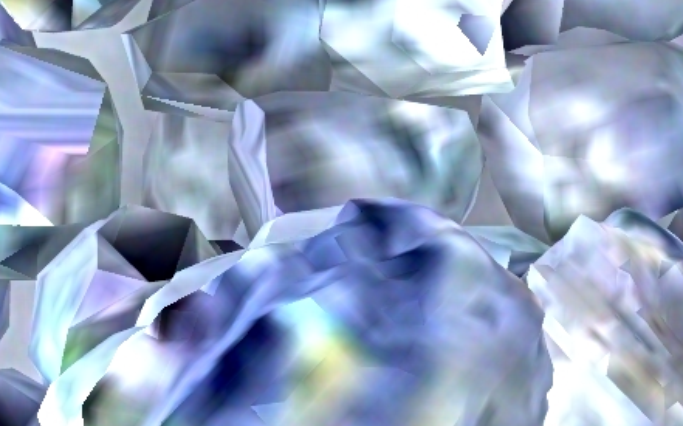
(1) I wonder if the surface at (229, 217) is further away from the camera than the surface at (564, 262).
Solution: Yes.
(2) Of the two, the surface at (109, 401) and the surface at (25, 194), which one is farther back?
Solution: The surface at (25, 194).
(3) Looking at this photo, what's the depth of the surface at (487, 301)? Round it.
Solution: 4 inches.
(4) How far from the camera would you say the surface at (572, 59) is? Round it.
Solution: 6 inches.
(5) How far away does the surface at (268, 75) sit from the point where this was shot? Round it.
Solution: 6 inches.
